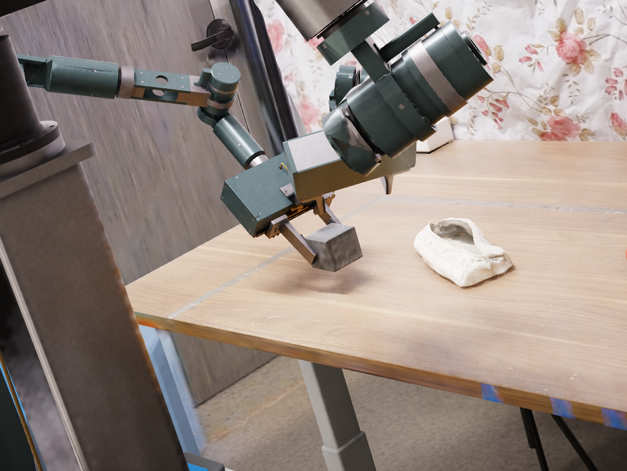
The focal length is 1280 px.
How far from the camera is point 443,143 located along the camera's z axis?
237.4 centimetres

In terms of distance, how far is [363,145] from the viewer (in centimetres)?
100.8

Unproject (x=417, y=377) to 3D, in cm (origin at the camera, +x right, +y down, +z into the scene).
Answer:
(12.5, 17.1, 154.2)

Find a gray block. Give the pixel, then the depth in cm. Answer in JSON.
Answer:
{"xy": [341, 242], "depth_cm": 180.8}

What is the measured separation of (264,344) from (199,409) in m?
1.986

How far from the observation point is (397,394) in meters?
3.440

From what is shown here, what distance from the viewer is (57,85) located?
1.825 m

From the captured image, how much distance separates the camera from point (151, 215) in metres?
3.674

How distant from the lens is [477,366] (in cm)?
149.6

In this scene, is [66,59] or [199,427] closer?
[66,59]

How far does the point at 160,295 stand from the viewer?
2.039 metres

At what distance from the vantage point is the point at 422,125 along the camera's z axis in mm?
998

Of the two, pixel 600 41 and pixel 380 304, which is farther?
pixel 600 41

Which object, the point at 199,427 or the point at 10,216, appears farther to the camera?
the point at 199,427

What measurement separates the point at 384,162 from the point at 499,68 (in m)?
0.739

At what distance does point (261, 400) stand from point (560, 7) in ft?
6.150

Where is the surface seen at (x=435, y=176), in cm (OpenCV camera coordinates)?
(21.2, -10.1, 221.7)

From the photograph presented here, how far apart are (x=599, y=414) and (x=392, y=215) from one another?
79.8 centimetres
